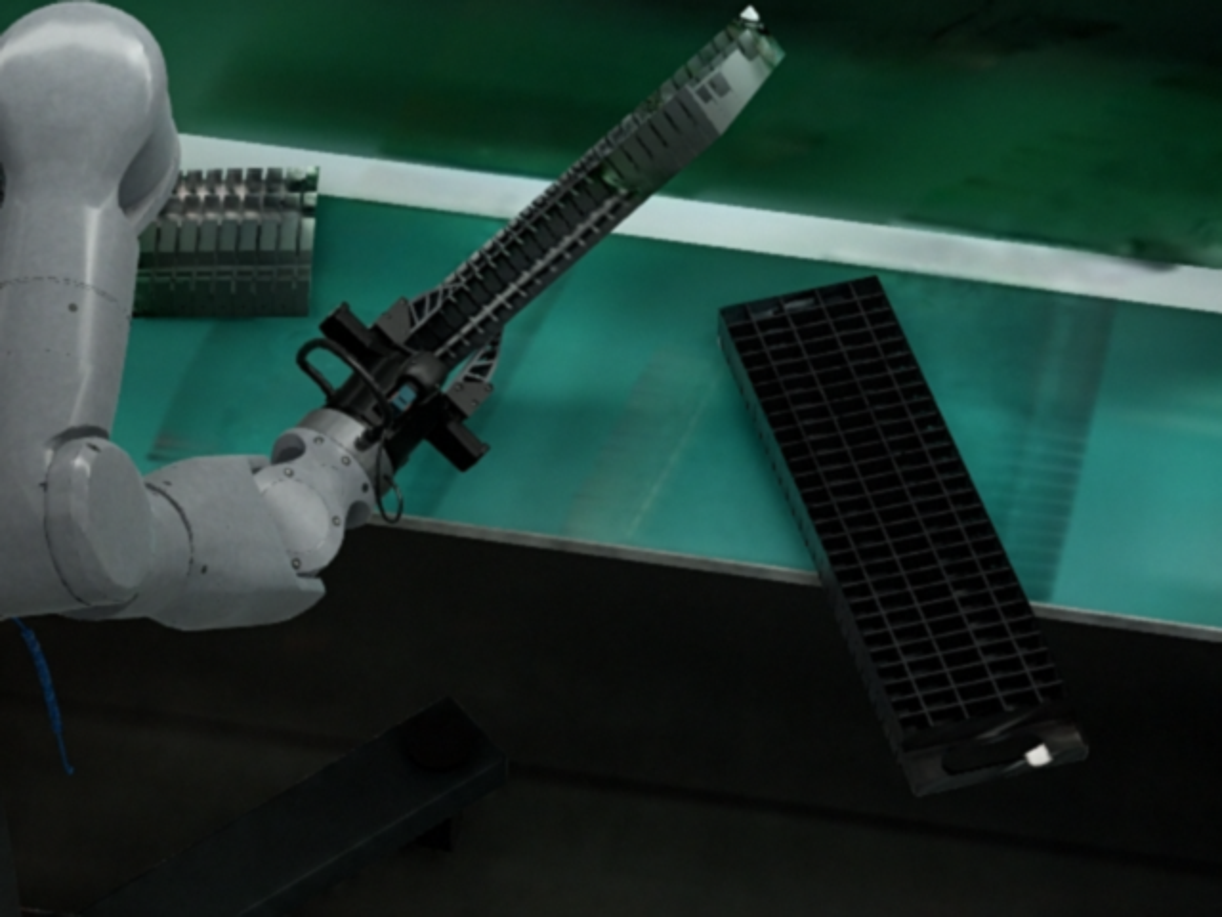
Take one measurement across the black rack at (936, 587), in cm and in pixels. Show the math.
Physical size: about 13.3 cm
Edge pixels: (815, 570), (981, 499)
Size in pixels = sqrt((981 - 815)^2 + (570 - 499)^2) = 181 px
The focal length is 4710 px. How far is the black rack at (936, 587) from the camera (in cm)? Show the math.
Depth = focal length * physical size / size in pixels = 4710 * 13.3 / 181 = 346.1 cm
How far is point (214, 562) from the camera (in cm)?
296.7
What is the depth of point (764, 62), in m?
3.17
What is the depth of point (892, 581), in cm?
334.0
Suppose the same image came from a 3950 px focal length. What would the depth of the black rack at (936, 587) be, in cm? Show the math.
Depth = focal length * physical size / size in pixels = 3950 * 13.3 / 181 = 290.2 cm
